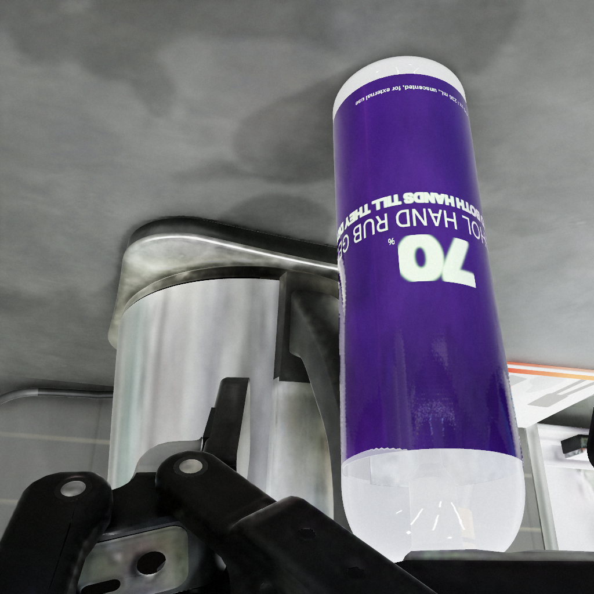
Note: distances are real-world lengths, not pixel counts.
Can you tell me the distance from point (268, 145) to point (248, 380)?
0.431 ft

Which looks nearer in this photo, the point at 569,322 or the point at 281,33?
the point at 281,33

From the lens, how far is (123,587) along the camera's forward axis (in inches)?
4.03

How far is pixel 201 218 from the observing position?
0.969ft

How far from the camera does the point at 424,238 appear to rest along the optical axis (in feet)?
0.569

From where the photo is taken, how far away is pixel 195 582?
0.108 metres

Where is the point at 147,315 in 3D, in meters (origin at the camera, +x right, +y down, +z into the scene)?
(-0.074, 0.009, 0.309)

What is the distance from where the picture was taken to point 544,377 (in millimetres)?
472

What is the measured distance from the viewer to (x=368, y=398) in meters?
0.160

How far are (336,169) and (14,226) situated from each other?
177 millimetres

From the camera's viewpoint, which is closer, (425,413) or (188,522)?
(188,522)

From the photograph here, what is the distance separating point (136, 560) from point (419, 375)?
0.081 meters

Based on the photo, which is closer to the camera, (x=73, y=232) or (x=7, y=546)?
(x=7, y=546)

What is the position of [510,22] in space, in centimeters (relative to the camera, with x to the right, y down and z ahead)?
(6.8, -8.7, 19.8)

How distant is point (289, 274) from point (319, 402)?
76 mm

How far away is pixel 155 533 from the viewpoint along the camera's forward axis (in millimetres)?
102

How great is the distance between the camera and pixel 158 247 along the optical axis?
293 mm
